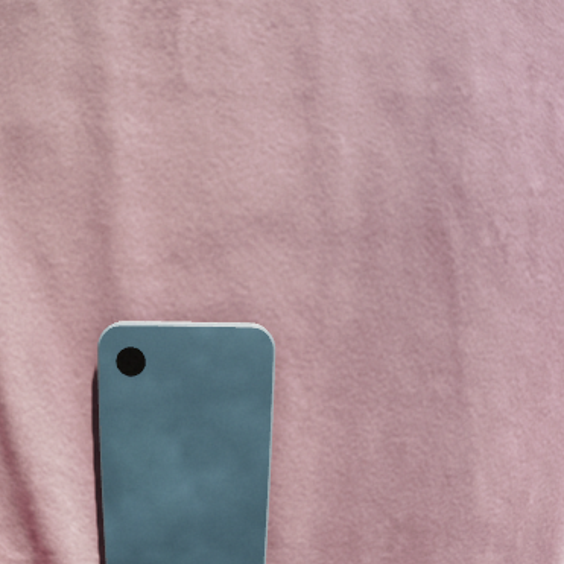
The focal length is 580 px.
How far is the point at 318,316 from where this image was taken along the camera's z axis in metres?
0.242

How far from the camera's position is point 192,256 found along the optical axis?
0.771 feet

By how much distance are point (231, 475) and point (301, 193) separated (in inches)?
4.71

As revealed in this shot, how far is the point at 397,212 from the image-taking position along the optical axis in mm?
245

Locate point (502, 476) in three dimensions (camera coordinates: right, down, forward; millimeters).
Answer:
(107, 89, 255)

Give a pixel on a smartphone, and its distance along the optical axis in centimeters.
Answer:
(216, 479), 23.0 centimeters

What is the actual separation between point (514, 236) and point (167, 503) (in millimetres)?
193

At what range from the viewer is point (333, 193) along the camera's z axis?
24.1cm

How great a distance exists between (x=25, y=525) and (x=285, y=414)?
129 mm

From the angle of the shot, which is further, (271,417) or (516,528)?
(516,528)

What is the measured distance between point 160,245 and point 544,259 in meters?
0.173

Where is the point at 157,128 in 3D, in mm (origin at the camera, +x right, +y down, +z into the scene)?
(-50, -64, 232)

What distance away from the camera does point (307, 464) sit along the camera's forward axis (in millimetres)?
243

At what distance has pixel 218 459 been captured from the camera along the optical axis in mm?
230

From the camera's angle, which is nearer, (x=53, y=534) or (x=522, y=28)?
(x=53, y=534)

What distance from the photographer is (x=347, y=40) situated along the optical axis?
24.0cm

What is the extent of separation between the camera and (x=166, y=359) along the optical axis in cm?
22.6
